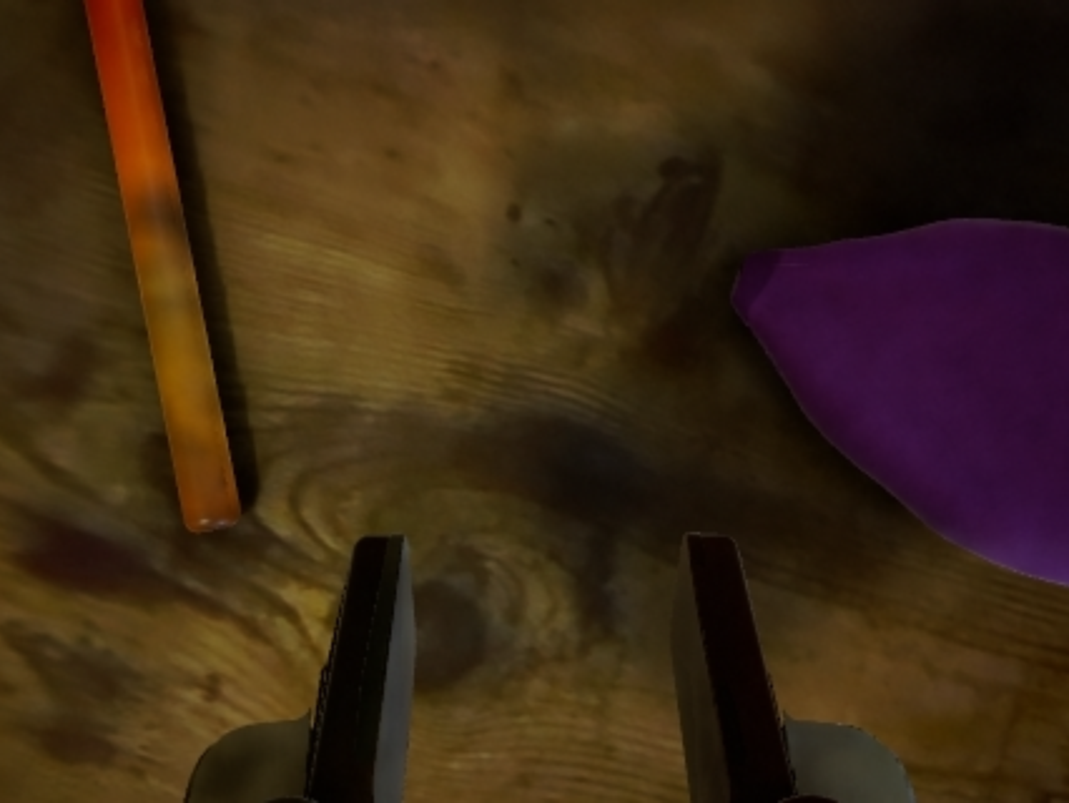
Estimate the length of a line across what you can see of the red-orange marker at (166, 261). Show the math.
Actual span ≈ 1.2 cm
Endpoints: (135, 268), (190, 257)
Span in the image = sqrt((190 - 135)^2 + (268 - 257)^2) = 56 px
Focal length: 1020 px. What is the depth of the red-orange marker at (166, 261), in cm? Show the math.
Depth = focal length * actual span / span in the image = 1020 * 1.2 / 56 = 21.9 cm
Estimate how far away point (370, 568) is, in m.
0.12
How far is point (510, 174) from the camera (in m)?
0.24
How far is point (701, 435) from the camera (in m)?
0.24
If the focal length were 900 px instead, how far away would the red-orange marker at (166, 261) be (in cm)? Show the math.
Depth = focal length * actual span / span in the image = 900 * 1.2 / 56 = 19.3 cm
